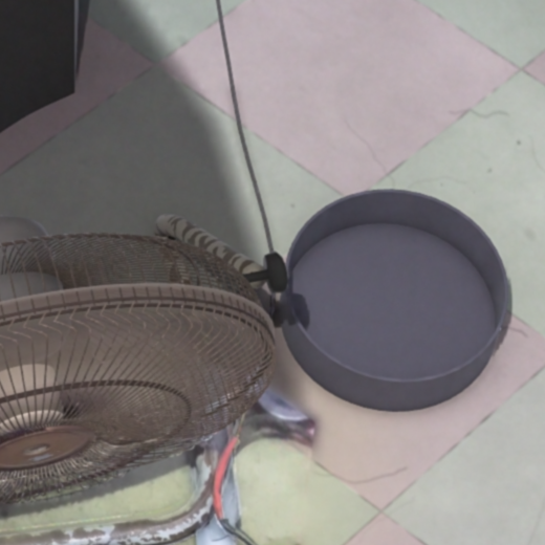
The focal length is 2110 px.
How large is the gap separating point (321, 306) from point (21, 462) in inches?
20.15

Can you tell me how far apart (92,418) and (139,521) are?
0.316 m

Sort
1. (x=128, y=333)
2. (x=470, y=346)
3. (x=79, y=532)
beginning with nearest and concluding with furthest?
(x=128, y=333) < (x=79, y=532) < (x=470, y=346)

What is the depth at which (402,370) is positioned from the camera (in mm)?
2349

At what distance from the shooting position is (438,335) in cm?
237.6

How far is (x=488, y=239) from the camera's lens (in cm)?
237.0

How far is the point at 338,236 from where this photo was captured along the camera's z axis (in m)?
2.436

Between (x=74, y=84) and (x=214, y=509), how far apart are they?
586mm

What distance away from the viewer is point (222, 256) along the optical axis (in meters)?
2.128

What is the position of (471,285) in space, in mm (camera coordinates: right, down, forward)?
(228, 15, 2415)

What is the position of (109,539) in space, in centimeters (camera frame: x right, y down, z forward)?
(-16.9, 27.6, 218.7)

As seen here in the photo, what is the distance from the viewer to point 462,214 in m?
2.385

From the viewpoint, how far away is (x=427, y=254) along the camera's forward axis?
7.981 feet

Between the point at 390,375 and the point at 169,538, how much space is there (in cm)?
32.3

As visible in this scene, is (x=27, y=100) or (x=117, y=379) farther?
(x=27, y=100)

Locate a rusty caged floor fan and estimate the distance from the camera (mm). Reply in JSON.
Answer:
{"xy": [123, 345], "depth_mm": 1802}

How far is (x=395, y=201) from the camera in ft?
7.910

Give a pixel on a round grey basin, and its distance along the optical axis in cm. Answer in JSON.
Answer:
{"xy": [388, 340], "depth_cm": 236.8}

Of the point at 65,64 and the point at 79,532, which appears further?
the point at 65,64
